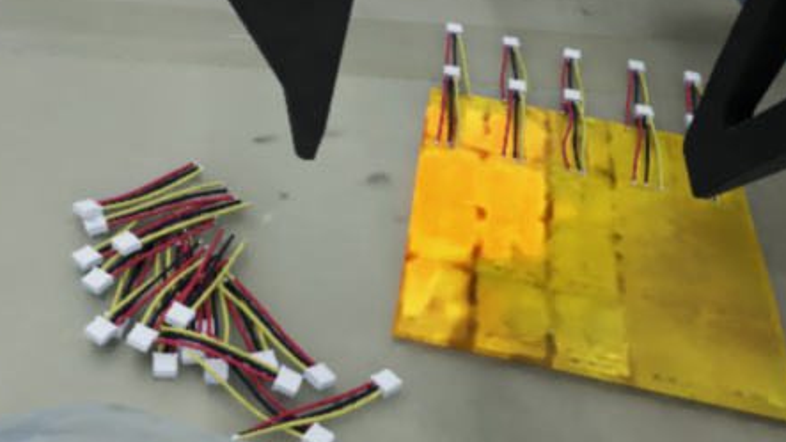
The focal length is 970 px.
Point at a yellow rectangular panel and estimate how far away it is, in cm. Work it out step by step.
Location: (597, 199)
Edge pixels: (417, 177), (760, 251)
Apparent span = sqrt((760 - 417)^2 + (251 - 177)^2) = 351 px
True span: about 11.8 cm
Depth = focal length * true span / apparent span = 970 * 11.8 / 351 = 32.6 cm
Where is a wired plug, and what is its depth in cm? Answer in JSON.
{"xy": [94, 277], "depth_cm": 28.1}
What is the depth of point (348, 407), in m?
0.262
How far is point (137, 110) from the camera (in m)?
0.352
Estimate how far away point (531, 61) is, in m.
0.410
